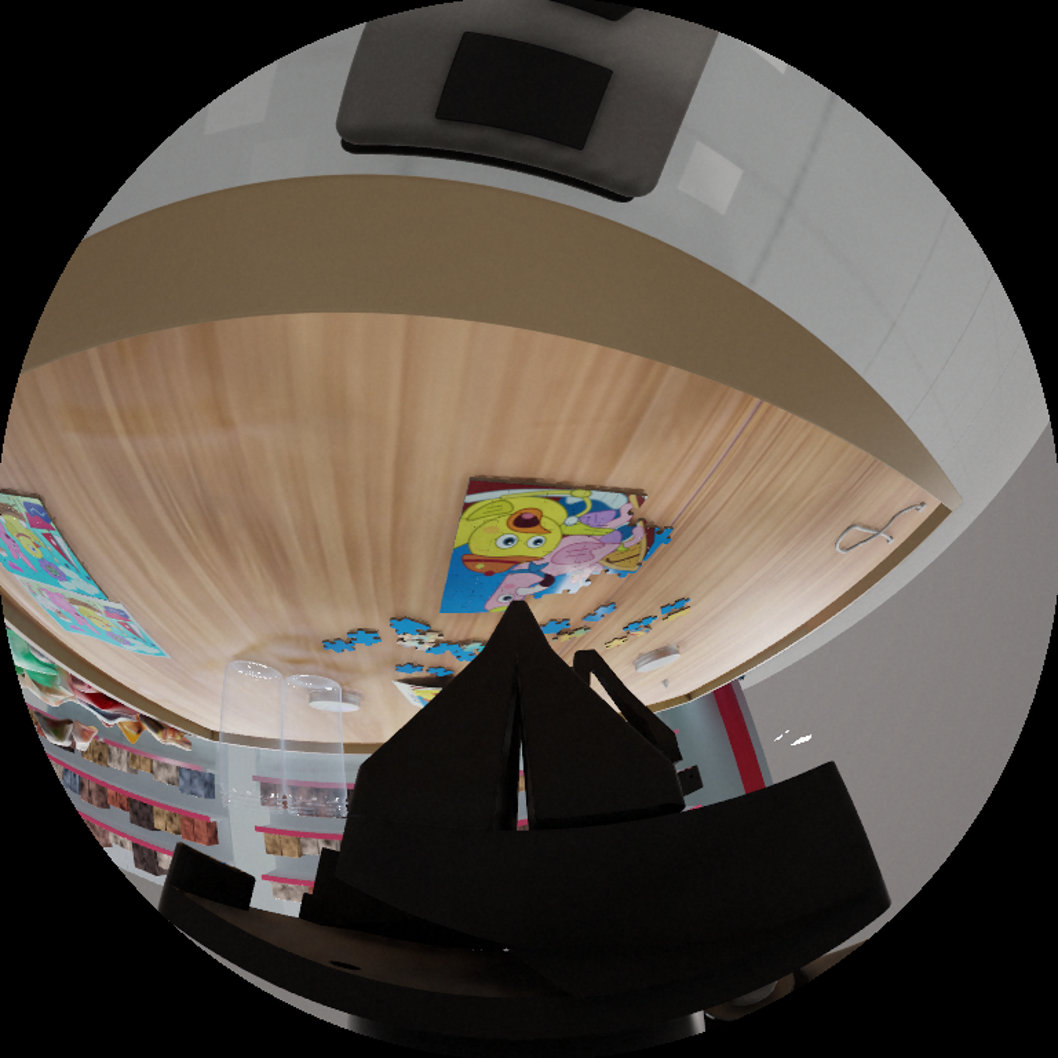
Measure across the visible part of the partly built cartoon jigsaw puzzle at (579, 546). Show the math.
True span: about 7.3 cm
Opposite edges: (485, 557), (633, 541)
Apparent span = sqrt((633 - 485)^2 + (557 - 541)^2) = 149 px
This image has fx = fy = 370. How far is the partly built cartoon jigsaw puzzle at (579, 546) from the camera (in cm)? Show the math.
Distance = focal length * true span / apparent span = 370 * 7.3 / 149 = 18.1 cm
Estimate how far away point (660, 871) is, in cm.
2.7
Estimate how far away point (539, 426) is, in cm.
11.5
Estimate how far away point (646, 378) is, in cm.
10.6
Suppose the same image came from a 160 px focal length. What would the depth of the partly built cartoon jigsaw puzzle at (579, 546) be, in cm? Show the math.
Distance = focal length * true span / apparent span = 160 * 7.3 / 149 = 7.8 cm
